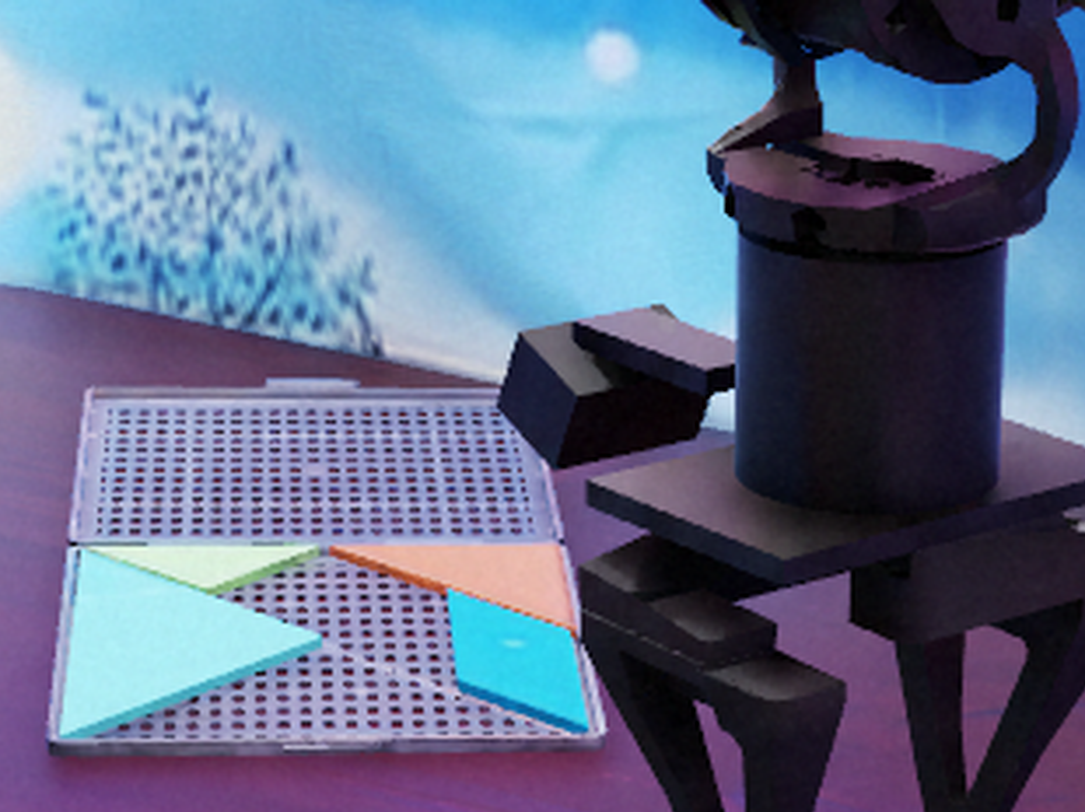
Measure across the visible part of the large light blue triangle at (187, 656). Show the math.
True size ≈ 5.6 cm
Opposite edges: (70, 643), (272, 667)
Size in pixels = sqrt((272 - 70)^2 + (667 - 643)^2) = 203 px
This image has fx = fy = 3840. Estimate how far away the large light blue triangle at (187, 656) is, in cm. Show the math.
Distance = focal length * true size / size in pixels = 3840 * 5.6 / 203 = 105.9 cm
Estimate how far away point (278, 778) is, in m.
1.004
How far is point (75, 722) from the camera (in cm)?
101.7
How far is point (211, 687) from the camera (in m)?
1.051
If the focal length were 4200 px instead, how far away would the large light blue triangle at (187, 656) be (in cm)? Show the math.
Distance = focal length * true size / size in pixels = 4200 * 5.6 / 203 = 115.9 cm
